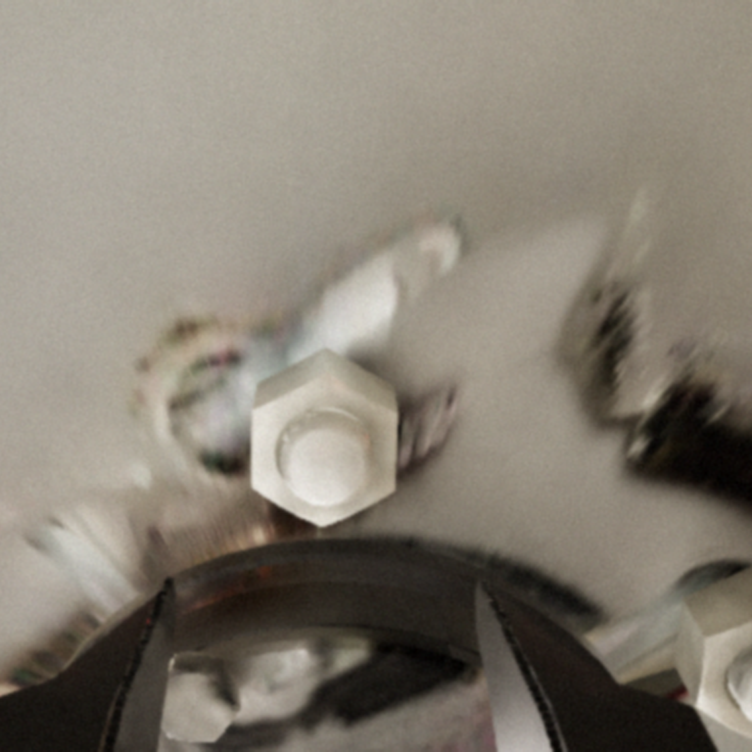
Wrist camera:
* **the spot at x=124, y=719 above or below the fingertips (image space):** below
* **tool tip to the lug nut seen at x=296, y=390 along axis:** 4 cm
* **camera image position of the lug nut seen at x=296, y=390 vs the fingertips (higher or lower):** higher
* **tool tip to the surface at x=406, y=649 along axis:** 3 cm
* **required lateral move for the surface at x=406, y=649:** right
